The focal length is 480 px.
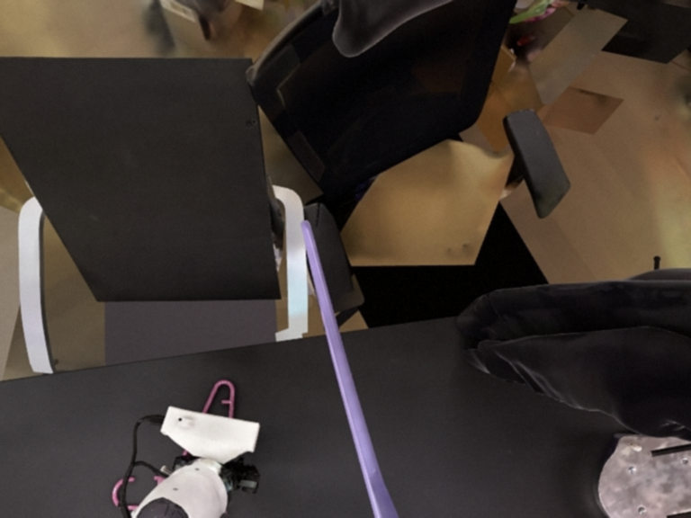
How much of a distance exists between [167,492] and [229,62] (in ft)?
1.988

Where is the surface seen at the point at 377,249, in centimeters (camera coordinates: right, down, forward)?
(8.1, -2.4, 122.3)

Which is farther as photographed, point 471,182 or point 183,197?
point 471,182

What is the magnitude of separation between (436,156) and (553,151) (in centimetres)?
28.1

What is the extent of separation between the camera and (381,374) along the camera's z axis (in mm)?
905

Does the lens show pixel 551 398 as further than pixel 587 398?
Yes

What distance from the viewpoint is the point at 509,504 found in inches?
34.58

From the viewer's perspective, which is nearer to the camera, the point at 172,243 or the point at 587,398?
the point at 587,398

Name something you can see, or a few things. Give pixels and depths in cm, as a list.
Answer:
- purple hanger (370, 466): 25.9 cm
- black garment (633, 360): 52.9 cm

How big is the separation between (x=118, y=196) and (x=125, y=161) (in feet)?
0.300

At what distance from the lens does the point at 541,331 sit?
79.3 centimetres

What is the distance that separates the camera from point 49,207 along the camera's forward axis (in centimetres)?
95.4

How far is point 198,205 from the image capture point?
96.7 centimetres

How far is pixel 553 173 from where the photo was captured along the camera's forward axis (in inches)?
43.08

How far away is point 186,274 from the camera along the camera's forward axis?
112.5cm

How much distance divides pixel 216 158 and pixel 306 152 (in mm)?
170

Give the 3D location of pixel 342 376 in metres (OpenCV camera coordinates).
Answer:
(-0.002, 0.070, 0.287)

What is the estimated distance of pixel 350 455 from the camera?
0.880 meters
